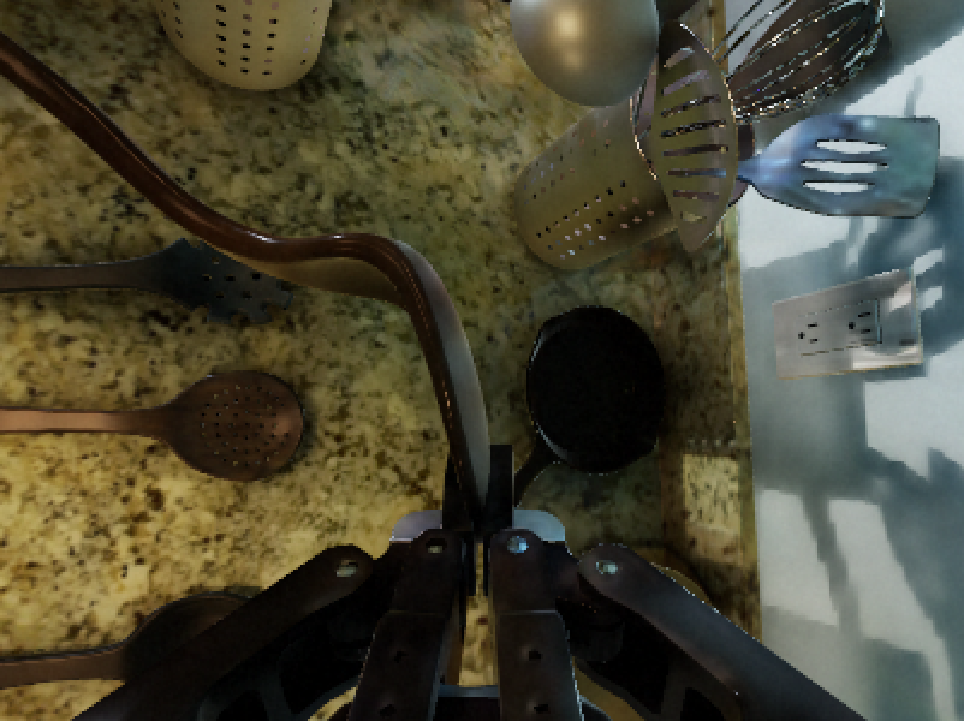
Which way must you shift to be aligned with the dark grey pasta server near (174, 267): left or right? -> Left.
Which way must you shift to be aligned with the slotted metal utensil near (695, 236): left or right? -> Right.
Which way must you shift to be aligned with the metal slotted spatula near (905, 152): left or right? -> Right.
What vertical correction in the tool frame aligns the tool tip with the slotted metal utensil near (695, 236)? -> Up by 2.8 centimetres.
